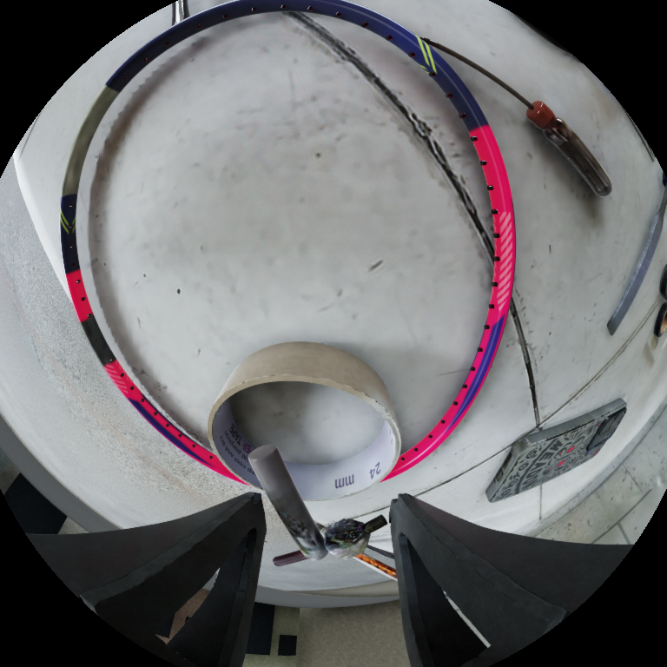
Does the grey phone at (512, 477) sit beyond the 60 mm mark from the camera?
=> Yep.
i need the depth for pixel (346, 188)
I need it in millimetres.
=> About 77 mm.
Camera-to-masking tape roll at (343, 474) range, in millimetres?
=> About 122 mm.
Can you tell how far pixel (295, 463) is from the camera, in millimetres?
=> About 133 mm.
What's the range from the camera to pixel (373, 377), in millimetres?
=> About 98 mm.
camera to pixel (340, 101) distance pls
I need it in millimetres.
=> About 62 mm.
